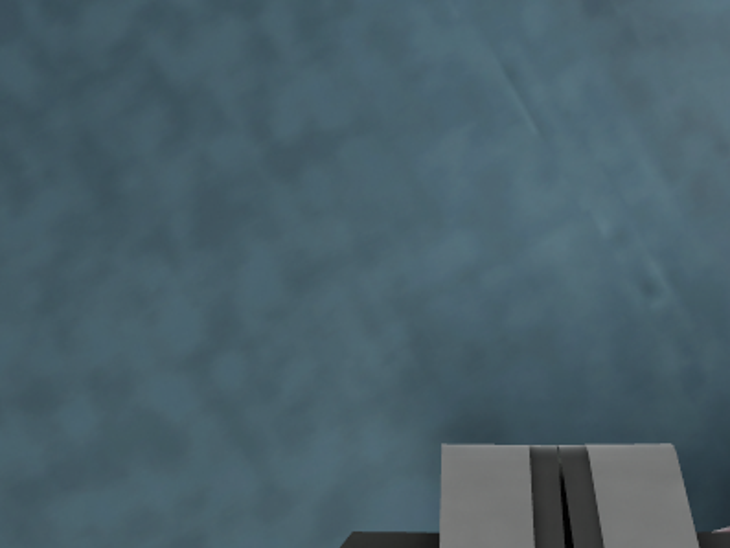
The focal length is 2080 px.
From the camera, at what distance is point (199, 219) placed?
27.1cm

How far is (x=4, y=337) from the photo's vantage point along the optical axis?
27.0 centimetres

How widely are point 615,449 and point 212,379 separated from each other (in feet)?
0.51

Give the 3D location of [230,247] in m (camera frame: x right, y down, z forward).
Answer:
(-0.017, -0.004, 0.271)

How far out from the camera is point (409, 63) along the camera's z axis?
271 millimetres

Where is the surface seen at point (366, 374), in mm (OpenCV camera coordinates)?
(0, 13, 273)

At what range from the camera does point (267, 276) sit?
10.70 inches

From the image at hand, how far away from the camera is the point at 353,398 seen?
0.897 ft

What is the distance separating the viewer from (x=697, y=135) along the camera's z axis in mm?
274

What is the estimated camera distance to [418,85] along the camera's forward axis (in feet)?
0.89

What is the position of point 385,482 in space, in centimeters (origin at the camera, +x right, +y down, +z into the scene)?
(0.3, 2.7, 27.4)

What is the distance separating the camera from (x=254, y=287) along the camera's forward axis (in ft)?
0.89

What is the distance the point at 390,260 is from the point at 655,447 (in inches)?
6.07

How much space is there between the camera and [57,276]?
0.27 metres
